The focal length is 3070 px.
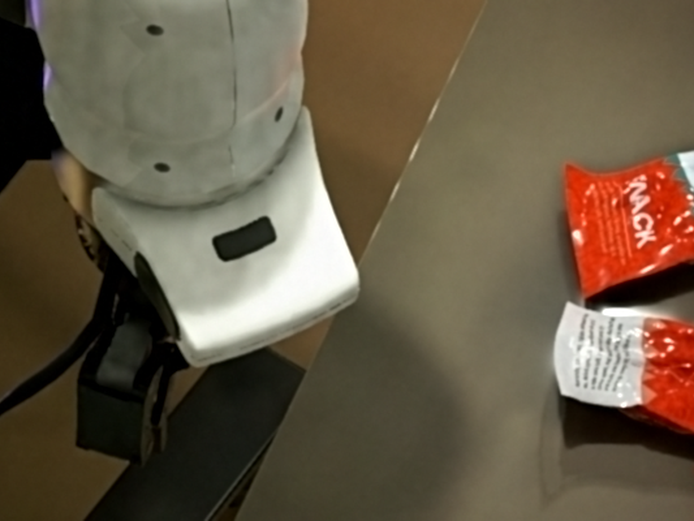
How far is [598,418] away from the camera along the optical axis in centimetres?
144.4

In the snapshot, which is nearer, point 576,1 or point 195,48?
point 195,48

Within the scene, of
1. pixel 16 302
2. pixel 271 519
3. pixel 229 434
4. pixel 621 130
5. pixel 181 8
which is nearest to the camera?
pixel 181 8

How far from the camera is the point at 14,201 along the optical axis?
8.585 feet

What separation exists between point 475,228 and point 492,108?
74 mm

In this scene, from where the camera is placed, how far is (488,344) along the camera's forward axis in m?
1.466

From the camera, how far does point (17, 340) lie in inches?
99.97

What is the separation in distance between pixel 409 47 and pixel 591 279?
4.157ft

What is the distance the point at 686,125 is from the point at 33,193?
1167mm

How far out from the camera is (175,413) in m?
2.395

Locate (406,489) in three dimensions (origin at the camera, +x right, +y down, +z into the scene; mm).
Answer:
(28, 106, 1422)

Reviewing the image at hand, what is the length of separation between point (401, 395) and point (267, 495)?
0.083 m

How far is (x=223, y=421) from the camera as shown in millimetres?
2393

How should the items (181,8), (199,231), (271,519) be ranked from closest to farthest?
(181,8), (199,231), (271,519)

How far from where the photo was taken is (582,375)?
55.64 inches

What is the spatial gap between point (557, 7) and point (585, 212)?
0.142 metres

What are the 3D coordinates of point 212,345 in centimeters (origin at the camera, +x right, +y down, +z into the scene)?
(-4.5, 2.9, 102.9)

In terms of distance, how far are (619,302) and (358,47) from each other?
1258 mm

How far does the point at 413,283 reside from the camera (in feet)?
4.872

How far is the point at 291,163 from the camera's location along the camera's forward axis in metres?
1.043

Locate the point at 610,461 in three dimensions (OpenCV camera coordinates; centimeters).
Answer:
(12.3, 9.4, 143.2)

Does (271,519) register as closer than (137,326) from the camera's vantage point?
No

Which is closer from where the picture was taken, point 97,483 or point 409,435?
point 409,435
